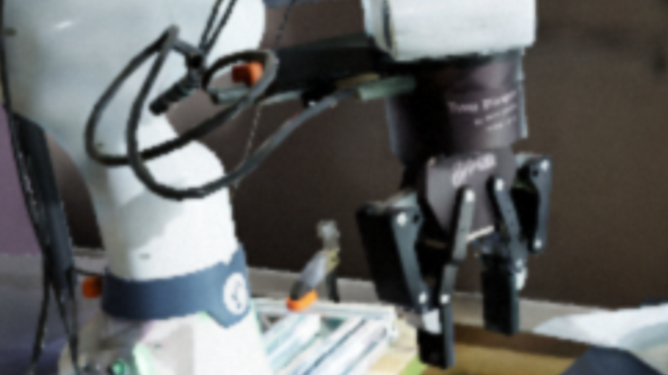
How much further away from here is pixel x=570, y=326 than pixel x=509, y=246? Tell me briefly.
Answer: Pixel x=570, y=326 sits 525 mm further back.
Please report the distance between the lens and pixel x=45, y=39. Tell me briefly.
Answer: Its depth is about 665 mm.
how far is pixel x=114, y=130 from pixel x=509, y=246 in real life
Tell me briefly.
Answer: They're about 321 mm apart.
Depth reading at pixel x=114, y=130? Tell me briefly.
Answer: Its depth is about 719 mm.
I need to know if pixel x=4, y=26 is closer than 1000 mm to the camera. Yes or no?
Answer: Yes
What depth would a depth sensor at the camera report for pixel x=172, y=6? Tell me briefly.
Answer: About 739 mm from the camera.
